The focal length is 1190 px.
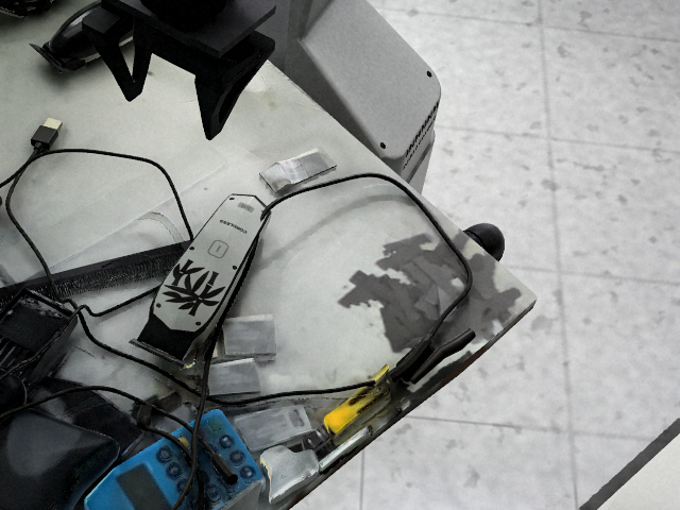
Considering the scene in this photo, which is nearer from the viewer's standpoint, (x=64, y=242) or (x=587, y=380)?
(x=64, y=242)

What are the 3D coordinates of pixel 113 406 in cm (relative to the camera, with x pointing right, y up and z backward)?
(-15.0, -10.0, -78.8)

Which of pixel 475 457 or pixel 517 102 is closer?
pixel 475 457

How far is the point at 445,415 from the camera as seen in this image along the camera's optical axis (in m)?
1.966

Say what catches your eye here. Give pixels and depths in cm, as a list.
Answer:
- black cable [214, 401]: 79.4 cm
- black long comb [164, 253]: 86.6 cm
- black-and-white trimmer [201, 273]: 81.8 cm

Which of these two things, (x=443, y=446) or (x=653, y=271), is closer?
(x=443, y=446)

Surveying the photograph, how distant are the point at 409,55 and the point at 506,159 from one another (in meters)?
0.485

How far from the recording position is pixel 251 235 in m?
0.850

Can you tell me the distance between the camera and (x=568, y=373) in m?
2.040

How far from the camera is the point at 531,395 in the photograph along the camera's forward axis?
2.006 meters

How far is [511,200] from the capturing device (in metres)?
2.263

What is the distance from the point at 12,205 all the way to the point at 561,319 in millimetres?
1387

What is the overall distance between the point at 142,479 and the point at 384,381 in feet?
0.592

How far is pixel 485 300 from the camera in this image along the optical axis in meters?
0.875

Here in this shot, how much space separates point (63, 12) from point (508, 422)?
1.190m

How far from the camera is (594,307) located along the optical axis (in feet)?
6.989

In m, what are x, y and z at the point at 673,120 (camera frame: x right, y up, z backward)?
(0.682, 0.275, -2.436)

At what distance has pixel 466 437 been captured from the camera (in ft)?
6.385
